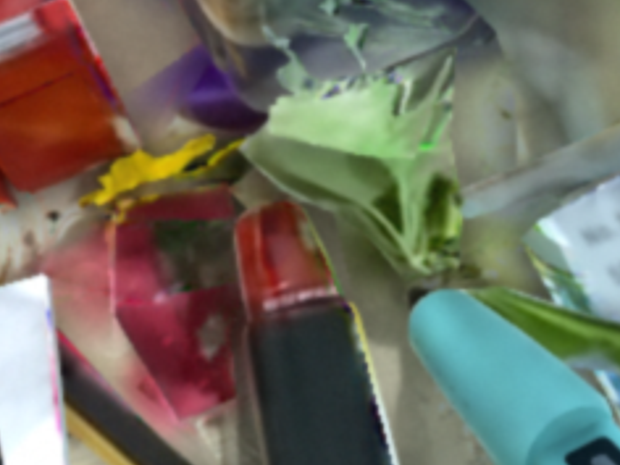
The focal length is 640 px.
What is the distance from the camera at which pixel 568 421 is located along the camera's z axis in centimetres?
17.1

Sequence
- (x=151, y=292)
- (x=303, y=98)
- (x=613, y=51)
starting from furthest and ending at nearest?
(x=151, y=292), (x=613, y=51), (x=303, y=98)

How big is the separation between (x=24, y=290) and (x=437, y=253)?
154 mm

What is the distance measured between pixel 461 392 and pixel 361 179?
0.075m

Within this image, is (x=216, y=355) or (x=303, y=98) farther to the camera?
(x=216, y=355)

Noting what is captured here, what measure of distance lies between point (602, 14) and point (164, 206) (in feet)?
0.604

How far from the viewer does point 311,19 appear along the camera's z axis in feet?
0.728

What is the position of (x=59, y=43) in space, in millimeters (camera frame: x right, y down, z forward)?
(-85, -64, 207)

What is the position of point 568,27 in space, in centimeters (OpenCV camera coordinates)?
(9.9, -7.9, 24.2)

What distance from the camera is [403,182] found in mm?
225

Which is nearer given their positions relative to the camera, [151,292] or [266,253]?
[266,253]

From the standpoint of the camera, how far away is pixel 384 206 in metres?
0.227

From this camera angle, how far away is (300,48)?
0.237m

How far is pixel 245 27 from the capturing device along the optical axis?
22.4cm

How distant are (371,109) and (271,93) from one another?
6.8cm

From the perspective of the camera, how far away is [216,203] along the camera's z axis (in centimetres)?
26.8

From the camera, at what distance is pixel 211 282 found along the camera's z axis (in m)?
0.255
